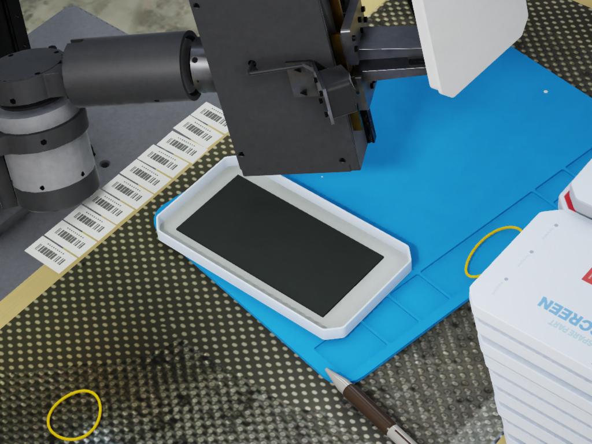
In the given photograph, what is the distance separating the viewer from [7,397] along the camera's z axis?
102.0 cm

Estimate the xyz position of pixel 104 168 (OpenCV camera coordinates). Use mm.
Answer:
(-217, -61, 1810)

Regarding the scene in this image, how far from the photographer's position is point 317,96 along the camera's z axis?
3.355 feet

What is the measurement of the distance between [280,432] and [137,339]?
0.122 m

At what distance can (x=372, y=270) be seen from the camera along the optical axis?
106.5cm

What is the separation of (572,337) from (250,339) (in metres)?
0.245

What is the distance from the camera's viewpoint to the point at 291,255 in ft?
3.532

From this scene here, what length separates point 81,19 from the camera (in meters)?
1.994

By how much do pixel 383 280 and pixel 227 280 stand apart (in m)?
0.104

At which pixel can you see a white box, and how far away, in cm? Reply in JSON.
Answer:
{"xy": [271, 249], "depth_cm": 108.2}

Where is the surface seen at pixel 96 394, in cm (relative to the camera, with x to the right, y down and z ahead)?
(-12.7, 10.9, 101.3)

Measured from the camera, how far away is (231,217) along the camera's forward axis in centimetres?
110.5

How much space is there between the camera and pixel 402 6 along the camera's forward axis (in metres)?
1.258

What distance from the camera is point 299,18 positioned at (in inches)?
38.79

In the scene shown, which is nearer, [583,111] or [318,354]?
[318,354]

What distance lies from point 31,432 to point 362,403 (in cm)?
20.8

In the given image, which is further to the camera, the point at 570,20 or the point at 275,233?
the point at 570,20
